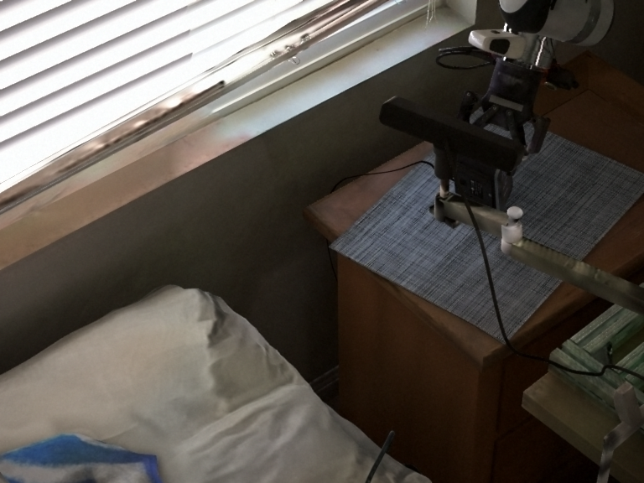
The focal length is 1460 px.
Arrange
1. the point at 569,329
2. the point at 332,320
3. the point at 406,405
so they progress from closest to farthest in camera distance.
the point at 569,329, the point at 406,405, the point at 332,320

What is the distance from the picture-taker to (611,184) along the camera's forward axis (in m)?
2.37

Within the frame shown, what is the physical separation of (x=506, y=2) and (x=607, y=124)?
1.547 ft

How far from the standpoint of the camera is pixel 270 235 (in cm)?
247.2

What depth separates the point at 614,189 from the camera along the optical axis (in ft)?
7.75

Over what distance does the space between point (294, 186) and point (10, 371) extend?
0.60 meters

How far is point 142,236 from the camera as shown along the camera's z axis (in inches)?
89.18

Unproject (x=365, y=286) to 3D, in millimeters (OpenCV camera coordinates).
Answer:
(71, 74, 2388)

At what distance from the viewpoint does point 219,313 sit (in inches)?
84.65

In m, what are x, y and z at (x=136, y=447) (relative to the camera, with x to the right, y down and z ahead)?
(-0.252, 0.279, 1.973)

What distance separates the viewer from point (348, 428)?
2.02 m

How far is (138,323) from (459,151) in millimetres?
651

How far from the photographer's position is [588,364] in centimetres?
192.6

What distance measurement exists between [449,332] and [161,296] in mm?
433

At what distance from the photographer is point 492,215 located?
171.3 cm

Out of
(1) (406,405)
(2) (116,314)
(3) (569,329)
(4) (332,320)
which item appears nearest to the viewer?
(2) (116,314)

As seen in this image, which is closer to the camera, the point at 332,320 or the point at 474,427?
the point at 474,427

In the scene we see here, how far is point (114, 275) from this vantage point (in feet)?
7.46

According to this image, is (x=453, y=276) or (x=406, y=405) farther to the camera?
(x=406, y=405)

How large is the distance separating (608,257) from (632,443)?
44.7 centimetres

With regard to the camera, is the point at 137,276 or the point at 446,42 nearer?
the point at 137,276

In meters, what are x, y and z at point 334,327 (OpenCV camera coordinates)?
(0.025, 0.163, 2.762)

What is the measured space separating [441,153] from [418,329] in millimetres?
650
